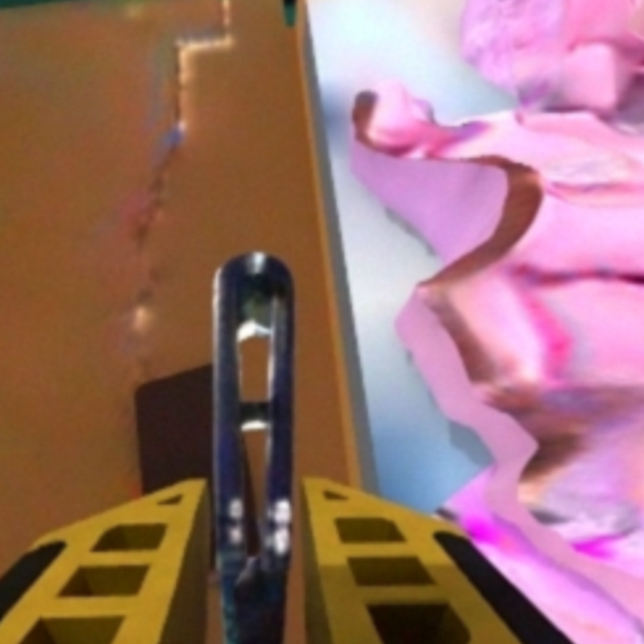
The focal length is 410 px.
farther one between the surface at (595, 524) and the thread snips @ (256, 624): surface at (595, 524)
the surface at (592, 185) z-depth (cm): 25
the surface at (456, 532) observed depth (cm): 7
